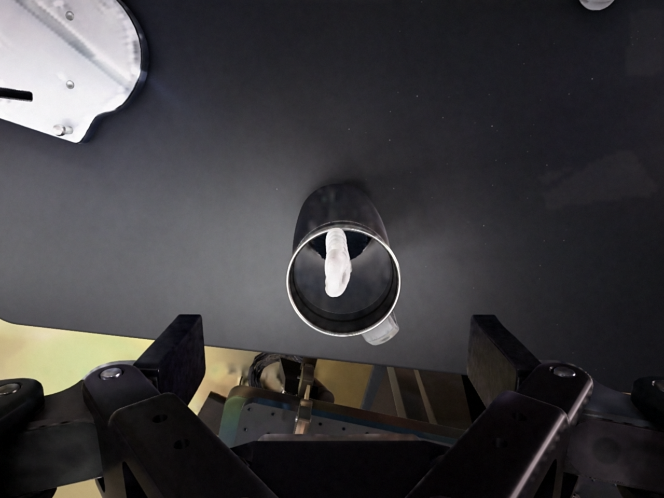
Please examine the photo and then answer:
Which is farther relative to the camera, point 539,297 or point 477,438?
point 539,297

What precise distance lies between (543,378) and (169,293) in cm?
53.5

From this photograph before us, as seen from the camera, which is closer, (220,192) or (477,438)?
(477,438)

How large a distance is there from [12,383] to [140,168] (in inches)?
18.82

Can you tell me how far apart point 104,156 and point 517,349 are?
1.749ft

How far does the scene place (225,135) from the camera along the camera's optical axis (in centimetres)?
51.9

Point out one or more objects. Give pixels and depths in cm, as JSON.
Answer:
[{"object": "white twisted utensil", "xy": [337, 270], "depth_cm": 20.4}]

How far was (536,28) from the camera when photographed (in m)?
0.491

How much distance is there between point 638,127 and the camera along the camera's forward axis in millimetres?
517

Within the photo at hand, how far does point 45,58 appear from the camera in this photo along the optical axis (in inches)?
18.82

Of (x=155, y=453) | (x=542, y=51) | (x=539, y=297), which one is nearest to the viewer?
(x=155, y=453)

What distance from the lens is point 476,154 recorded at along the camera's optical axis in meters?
0.525

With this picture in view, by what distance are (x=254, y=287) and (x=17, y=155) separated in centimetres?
31.5

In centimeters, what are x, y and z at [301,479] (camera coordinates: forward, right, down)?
(7.1, -0.5, 3.6)

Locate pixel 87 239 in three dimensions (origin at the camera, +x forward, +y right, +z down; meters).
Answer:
(0.550, -0.300, -0.011)

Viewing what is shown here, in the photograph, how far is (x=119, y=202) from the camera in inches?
21.18

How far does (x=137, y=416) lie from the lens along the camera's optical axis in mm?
76

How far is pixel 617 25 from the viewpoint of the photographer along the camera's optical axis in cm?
49.0
